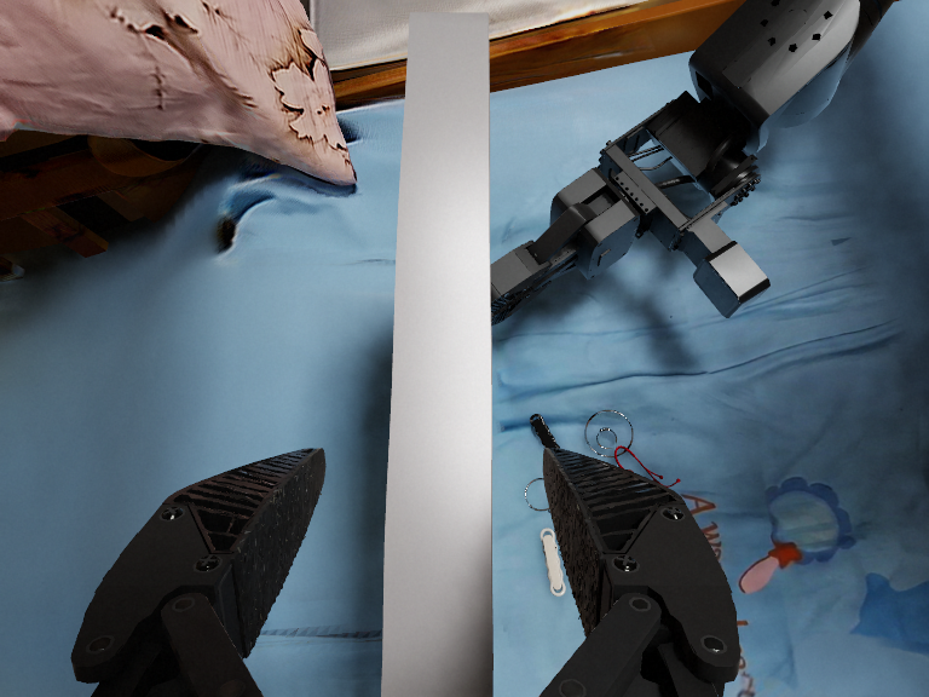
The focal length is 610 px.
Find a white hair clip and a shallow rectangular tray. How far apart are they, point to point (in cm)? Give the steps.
White hair clip: at (553, 571), depth: about 53.5 cm
Shallow rectangular tray: at (449, 68), depth: about 28.2 cm
Difference in the image plane: about 33.8 cm
Depth difference = 53.5 - 28.2 = 25.3 cm
Distance = sqrt(difference in the image plane^2 + depth difference^2) = sqrt(33.8^2 + 25.3^2) = 42.2 cm
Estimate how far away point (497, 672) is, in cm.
51.1
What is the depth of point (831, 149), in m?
0.615
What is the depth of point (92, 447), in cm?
78.4
